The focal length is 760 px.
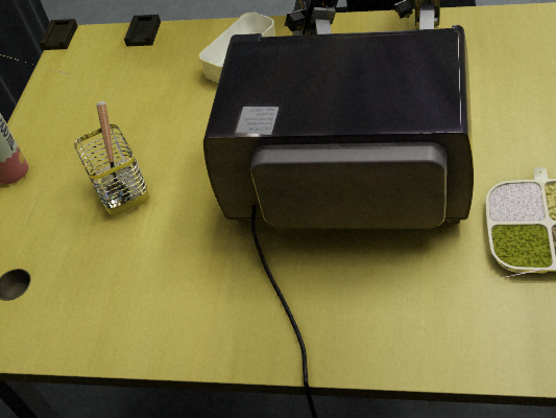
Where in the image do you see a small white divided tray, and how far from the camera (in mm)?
[538,181], 1115 mm

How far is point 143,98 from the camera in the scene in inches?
55.37

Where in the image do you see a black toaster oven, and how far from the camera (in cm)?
[275, 111], 102.5 cm

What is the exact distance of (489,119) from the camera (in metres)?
1.239

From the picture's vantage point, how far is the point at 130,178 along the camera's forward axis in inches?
50.06

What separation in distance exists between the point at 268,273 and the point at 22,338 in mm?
369

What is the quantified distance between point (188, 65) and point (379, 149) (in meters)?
0.598

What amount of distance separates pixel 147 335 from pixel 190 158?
0.344 metres

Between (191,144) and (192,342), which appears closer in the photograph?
(192,342)

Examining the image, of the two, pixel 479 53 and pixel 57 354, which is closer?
pixel 57 354

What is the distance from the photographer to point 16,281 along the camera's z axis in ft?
3.943

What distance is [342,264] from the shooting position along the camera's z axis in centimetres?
109.7

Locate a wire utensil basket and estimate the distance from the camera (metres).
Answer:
(140, 191), 1.210 metres

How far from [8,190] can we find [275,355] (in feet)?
1.921

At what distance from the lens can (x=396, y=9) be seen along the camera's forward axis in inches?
52.12

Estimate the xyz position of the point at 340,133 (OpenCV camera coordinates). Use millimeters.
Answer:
(81, -98, 979)

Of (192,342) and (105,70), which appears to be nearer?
(192,342)

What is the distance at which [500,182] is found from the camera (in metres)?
1.151

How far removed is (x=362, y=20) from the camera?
4.787 feet

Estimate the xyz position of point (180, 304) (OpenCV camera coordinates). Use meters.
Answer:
(-0.140, 0.138, 1.096)
